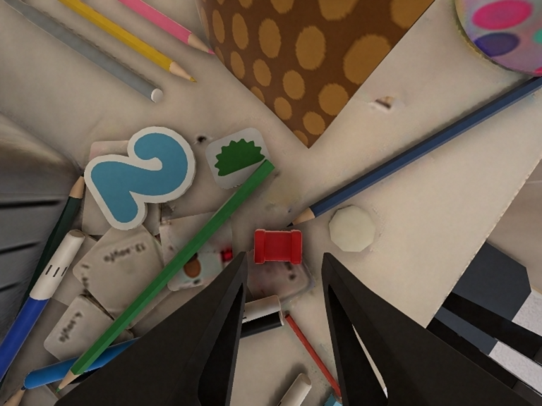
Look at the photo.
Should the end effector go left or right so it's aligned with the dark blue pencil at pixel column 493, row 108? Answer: right
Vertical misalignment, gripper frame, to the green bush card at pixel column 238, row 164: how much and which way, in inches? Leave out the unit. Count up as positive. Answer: 1.5
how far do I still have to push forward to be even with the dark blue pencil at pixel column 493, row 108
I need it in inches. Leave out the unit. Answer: 2.1
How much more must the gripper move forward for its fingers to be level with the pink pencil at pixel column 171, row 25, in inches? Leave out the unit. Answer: 3.1
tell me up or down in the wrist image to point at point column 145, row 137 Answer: up
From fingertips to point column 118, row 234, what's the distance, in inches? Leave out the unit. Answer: 3.9
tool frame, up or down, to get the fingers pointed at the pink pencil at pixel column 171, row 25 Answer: up
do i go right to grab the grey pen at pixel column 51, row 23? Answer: no
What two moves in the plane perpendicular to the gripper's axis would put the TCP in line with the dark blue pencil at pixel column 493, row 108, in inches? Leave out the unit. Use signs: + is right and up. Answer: [4.5, 2.6]
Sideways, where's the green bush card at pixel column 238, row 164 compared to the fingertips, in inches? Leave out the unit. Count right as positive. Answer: -1.1
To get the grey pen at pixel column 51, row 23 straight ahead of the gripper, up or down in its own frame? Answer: up
